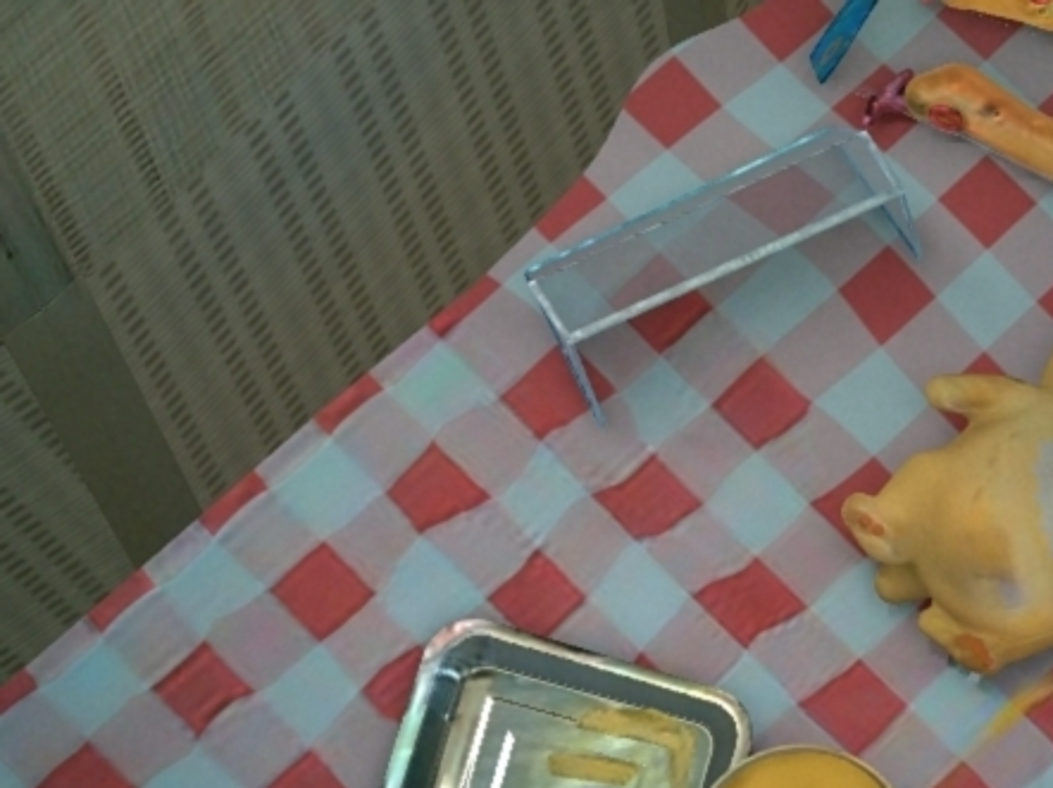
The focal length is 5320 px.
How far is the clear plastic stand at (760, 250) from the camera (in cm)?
280.1
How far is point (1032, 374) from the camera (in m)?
2.89
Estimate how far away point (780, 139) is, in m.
2.95
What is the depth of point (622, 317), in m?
2.79
